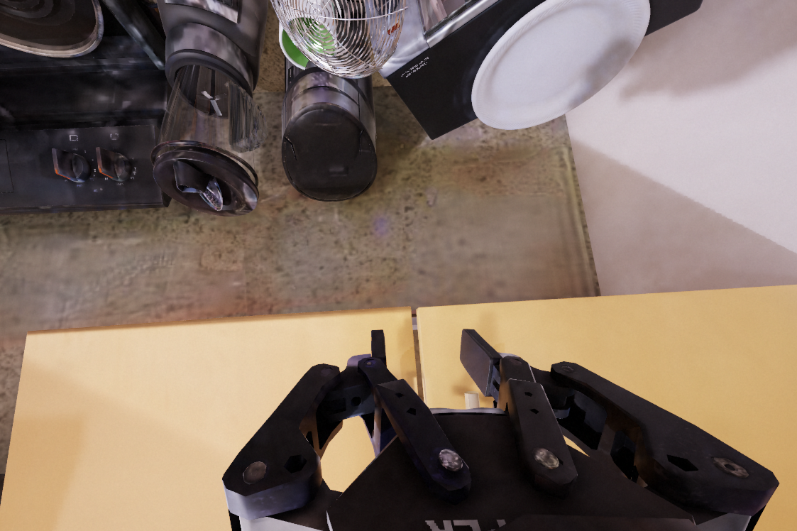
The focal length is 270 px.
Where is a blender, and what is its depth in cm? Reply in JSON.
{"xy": [195, 105], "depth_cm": 41.5}
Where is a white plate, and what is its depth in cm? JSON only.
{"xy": [575, 31], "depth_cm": 37.4}
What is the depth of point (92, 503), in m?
0.256
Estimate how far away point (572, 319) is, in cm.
27.7
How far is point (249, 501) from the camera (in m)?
0.064
